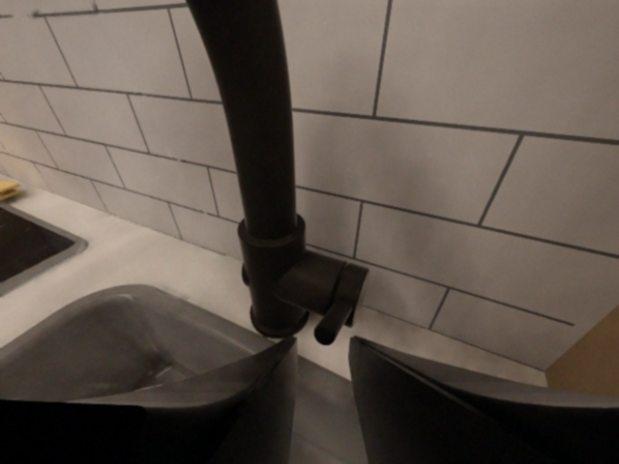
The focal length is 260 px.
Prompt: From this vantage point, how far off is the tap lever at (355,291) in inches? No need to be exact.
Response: Approx. 4 inches

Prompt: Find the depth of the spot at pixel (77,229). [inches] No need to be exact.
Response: Approx. 9 inches

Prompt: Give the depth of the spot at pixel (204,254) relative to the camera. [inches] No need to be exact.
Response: Approx. 8 inches

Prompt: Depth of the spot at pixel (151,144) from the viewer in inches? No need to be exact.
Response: Approx. 7 inches

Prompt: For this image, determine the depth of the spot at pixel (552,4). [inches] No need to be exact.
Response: Approx. 3 inches

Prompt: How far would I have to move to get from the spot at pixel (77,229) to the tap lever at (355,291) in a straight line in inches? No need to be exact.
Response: Approx. 10 inches

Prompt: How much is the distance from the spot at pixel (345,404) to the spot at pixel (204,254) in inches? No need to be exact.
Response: Approx. 6 inches

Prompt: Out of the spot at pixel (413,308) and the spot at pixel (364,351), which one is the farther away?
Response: The spot at pixel (413,308)

